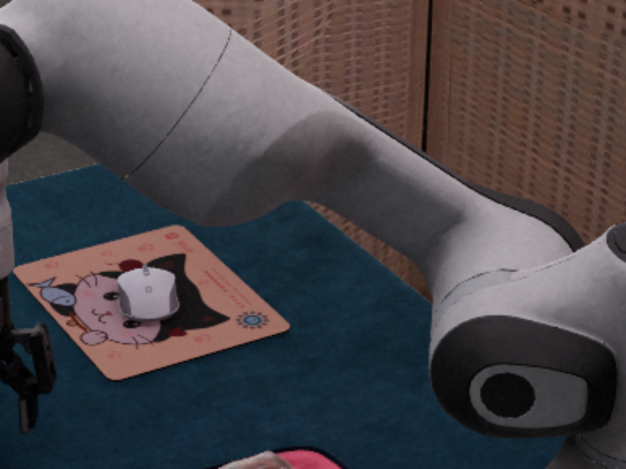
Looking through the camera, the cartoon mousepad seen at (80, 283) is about 220 centimetres away.
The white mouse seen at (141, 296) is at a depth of 212 centimetres.
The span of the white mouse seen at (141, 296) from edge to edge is 6 centimetres.
